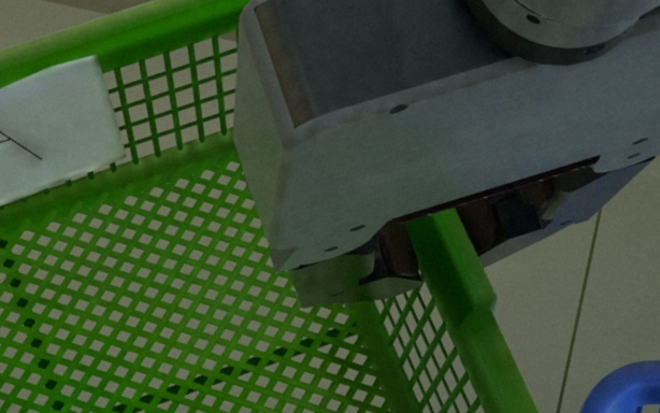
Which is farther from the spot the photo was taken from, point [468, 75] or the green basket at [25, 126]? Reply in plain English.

The green basket at [25, 126] is deeper.

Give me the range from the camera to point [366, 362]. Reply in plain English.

That's 77.0 cm.

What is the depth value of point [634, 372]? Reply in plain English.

Point [634, 372] sits about 82.9 cm away.

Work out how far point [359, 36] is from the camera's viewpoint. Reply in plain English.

Depth: 44.3 cm.

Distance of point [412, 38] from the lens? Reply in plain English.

Point [412, 38] sits about 44.4 cm away.

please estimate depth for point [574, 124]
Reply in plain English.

It's roughly 51.9 cm from the lens.

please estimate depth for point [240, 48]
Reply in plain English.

Roughly 47.1 cm.

